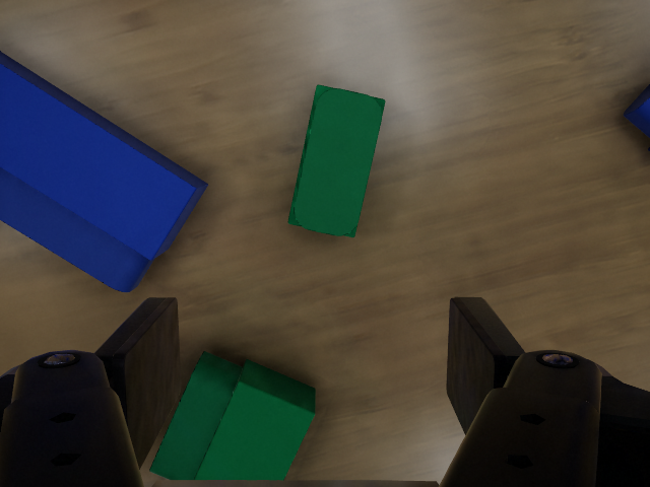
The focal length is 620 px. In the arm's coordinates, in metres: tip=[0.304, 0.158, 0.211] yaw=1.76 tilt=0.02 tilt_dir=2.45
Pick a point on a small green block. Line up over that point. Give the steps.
Small green block: pixel (340, 193)
Where the gripper would land: (315, 238)
Gap right in the image ≈ 0.010 m
Gap up in the image ≈ 0.025 m
Image right, in the arm's axes = (cos(yaw), sin(yaw)) = (cos(1.76), sin(1.76)) = (-0.188, 0.982)
Image up, in the arm's axes = (-sin(yaw), cos(yaw)) = (-0.982, -0.188)
Move = gap right · image right + gap up · image up = 0.010 · (-0.188, 0.982) + 0.025 · (-0.982, -0.188) = (-0.026, 0.005) m
New position = tip + move = (0.304, 0.158) + (-0.026, 0.005) = (0.278, 0.163) m
Distance to move = √((-0.026)² + 0.005²) = 0.026 m
Lined up already (within 0.02 m)? 0.026 ≥ 0.02, so no
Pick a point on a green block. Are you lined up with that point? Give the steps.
Green block: pixel (257, 413)
Where the gripper would land: (315, 238)
Gap right in the image ≈ -0.027 m
Gap up in the image ≈ -0.075 m
Image right, in the arm's axes = (cos(yaw), sin(yaw)) = (cos(1.76), sin(1.76)) = (-0.188, 0.982)
Image up, in the arm's axes = (-sin(yaw), cos(yaw)) = (-0.982, -0.188)
Move = gap right · image right + gap up · image up = -0.027 · (-0.188, 0.982) + (-0.075) · (-0.982, -0.188) = (0.079, -0.012) m
New position = tip + move = (0.304, 0.158) + (0.079, -0.012) = (0.383, 0.146) m
Distance to move = √(0.079² + (-0.012)²) = 0.080 m
Lined up (within 0.02 m)? 0.080 ≥ 0.02, so no
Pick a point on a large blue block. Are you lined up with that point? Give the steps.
Large blue block: pixel (65, 145)
Where the gripper would land: (315, 238)
Gap right in the image ≈ -0.106 m
Gap up in the image ≈ 0.045 m
Image right, in the arm's axes = (cos(yaw), sin(yaw)) = (cos(1.76), sin(1.76)) = (-0.188, 0.982)
Image up, in the arm's axes = (-sin(yaw), cos(yaw)) = (-0.982, -0.188)
Move = gap right · image right + gap up · image up = -0.106 · (-0.188, 0.982) + 0.045 · (-0.982, -0.188) = (-0.024, -0.113) m
New position = tip + move = (0.304, 0.158) + (-0.024, -0.113) = (0.280, 0.045) m
Distance to move = √((-0.024)² + (-0.113)²) = 0.116 m
Lined up (within 0.02 m)? 0.116 ≥ 0.02, so no
